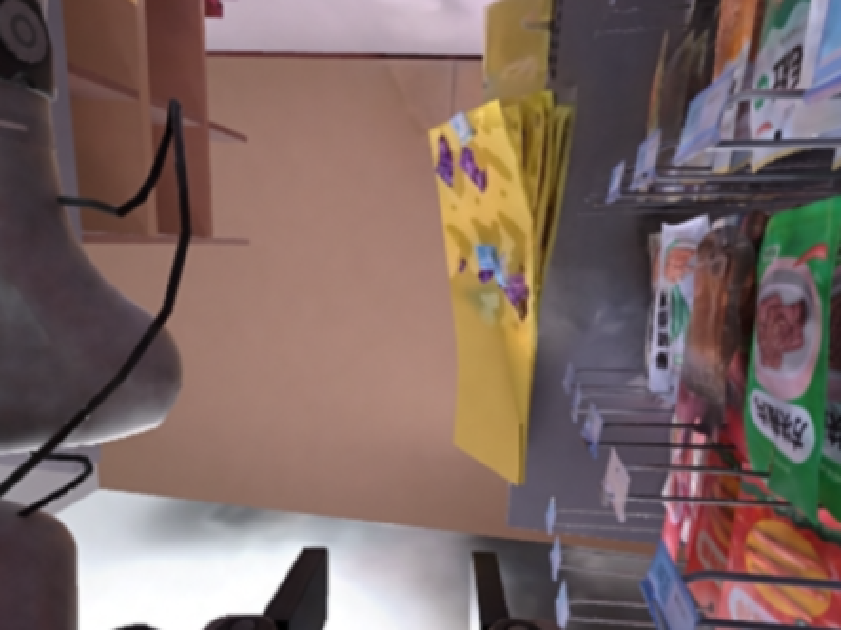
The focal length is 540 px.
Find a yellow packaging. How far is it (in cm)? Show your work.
Location: (484, 347)
Edge pixels: (475, 108), (505, 477)
Apparent size = √((505 - 475)² + (477 - 108)²) = 370 px
Actual size ≈ 72.7 cm
Distance from the camera = focal length · actual size / apparent size = 540 · 72.7 / 370 = 106.1 cm
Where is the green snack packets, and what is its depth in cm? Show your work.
Location: (784, 364)
Edge pixels: (777, 496), (806, 205)
Apparent size = √((806 - 777)² + (496 - 205)²) = 292 px
Actual size ≈ 25.4 cm
Distance from the camera = focal length · actual size / apparent size = 540 · 25.4 / 292 = 47.0 cm
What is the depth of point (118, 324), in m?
0.385
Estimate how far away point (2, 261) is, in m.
0.334
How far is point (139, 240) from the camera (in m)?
1.589
